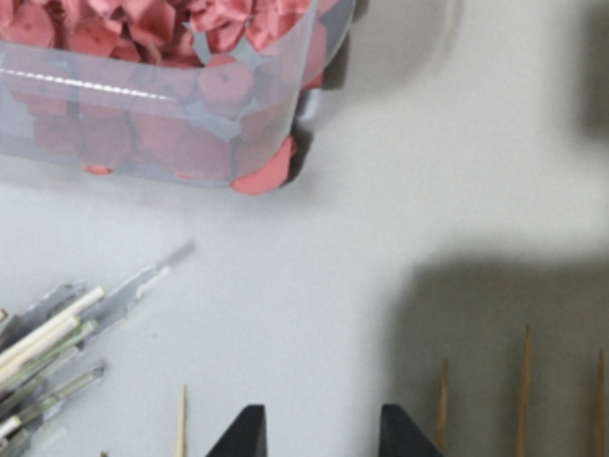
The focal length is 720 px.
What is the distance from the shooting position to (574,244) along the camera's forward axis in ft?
0.739

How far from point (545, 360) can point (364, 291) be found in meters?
0.058

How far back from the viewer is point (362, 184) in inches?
8.98

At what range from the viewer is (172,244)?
0.221 meters

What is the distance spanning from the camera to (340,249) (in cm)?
22.2

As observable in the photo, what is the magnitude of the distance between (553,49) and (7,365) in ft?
0.638

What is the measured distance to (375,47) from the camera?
9.50 inches

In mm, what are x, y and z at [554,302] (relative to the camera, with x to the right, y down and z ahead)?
(77, 23, 220)

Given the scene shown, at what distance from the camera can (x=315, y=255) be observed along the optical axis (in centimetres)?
22.1

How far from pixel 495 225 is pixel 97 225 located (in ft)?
0.403

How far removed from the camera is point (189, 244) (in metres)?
0.221

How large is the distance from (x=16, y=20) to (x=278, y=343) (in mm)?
122

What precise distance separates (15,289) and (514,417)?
5.99 inches

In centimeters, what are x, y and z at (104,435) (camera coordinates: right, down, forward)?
(-5.7, 5.9, 20.5)

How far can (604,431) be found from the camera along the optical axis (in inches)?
8.26

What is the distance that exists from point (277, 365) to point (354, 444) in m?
0.032

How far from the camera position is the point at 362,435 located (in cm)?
20.7

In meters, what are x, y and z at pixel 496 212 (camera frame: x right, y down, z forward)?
(0.061, -0.005, 0.227)
